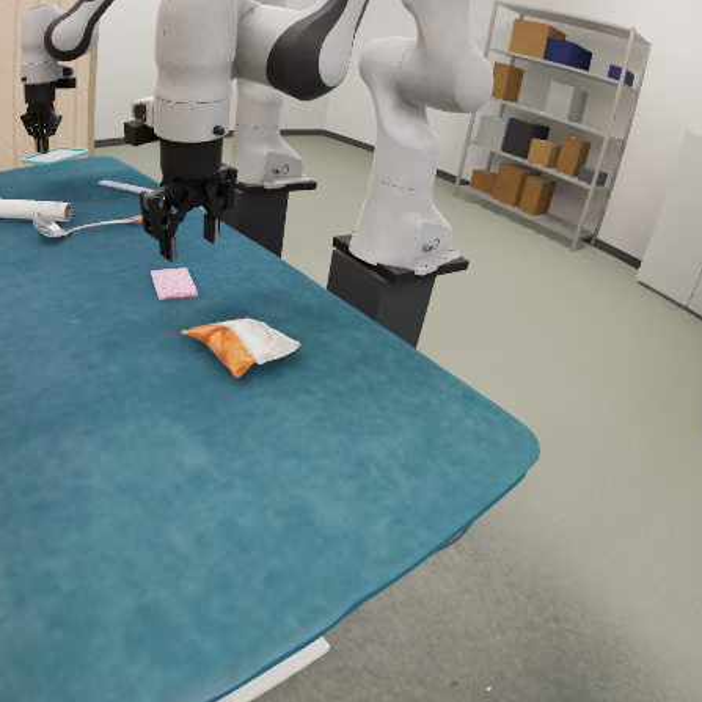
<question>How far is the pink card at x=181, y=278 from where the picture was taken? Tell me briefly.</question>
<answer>Maybe 72.9 centimeters.</answer>
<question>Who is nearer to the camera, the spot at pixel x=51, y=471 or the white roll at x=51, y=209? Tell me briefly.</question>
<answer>The spot at pixel x=51, y=471 is closer to the camera.</answer>
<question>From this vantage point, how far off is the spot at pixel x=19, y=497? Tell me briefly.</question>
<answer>It's 36.5 centimeters away.</answer>
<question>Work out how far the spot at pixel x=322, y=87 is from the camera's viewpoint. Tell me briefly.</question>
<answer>Somewhere near 49.5 centimeters.</answer>
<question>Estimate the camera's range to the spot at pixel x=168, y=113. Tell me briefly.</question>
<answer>Somewhere near 48.1 centimeters.</answer>
